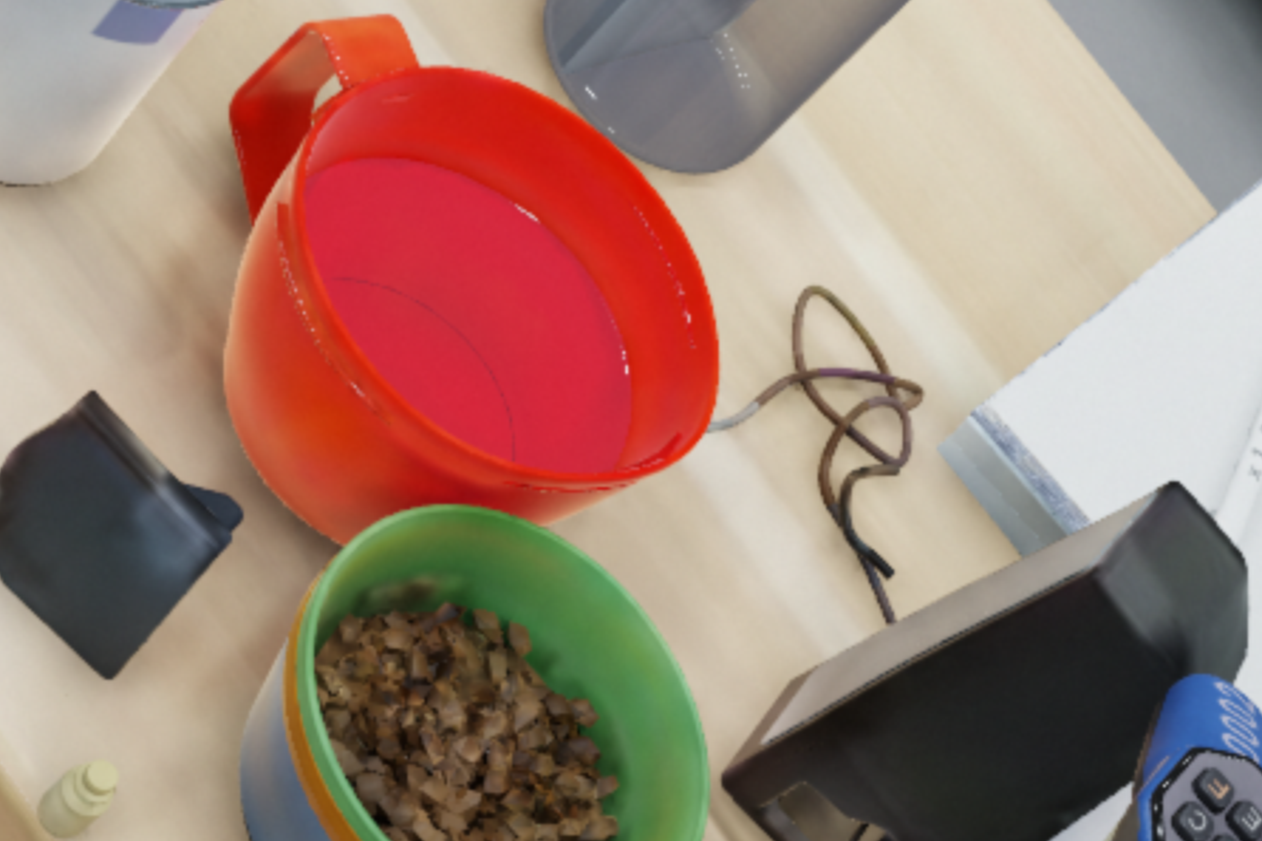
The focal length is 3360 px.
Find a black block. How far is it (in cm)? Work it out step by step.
Pixel: (94, 519)
Endpoints: (8, 453), (181, 599)
Size in the image = √((181 − 8)² + (599 − 453)²) = 226 px
Physical size ≈ 5.8 cm
Depth = focal length × physical size ÷ size in the image = 3360 × 5.8 ÷ 226 = 86.2 cm
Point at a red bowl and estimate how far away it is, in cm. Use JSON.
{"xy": [431, 267], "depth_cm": 97.9}
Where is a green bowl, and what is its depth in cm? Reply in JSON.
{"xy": [674, 791], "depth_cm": 90.0}
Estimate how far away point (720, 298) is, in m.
1.107
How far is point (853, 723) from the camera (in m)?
0.946
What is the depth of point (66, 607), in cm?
87.3
